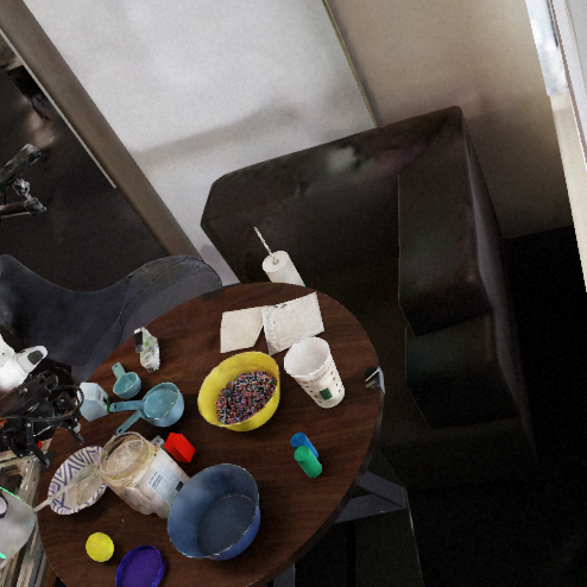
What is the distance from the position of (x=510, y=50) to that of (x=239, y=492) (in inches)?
69.59

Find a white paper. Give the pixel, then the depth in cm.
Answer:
[233, 329], 168.8 cm

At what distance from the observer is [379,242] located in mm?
2694

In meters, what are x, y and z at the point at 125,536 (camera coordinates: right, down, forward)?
(-0.315, 0.454, 1.418)

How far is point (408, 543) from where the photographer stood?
5.430 ft

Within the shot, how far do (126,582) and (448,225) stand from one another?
4.173ft

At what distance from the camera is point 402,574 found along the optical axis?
1614 millimetres

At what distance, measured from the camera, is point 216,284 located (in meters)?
2.897

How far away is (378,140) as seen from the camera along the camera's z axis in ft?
8.366

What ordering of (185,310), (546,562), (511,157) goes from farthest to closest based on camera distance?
(511,157) → (546,562) → (185,310)

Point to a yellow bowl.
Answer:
[218,382]

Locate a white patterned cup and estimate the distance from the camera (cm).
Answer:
(307,371), 143.8 cm

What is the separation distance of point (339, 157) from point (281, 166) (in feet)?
0.731

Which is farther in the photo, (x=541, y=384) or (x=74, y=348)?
(x=74, y=348)

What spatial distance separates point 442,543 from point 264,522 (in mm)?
1169

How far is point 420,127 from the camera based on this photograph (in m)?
2.506

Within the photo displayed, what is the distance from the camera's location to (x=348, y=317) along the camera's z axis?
5.154ft

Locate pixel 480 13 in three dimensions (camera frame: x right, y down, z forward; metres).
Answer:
(0.588, -0.879, 2.374)

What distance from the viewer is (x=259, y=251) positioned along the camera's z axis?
2.777 meters

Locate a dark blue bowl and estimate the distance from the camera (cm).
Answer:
(222,509), 136.7 cm

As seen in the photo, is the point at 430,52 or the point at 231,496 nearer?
the point at 231,496

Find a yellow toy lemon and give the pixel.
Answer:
(96, 543)
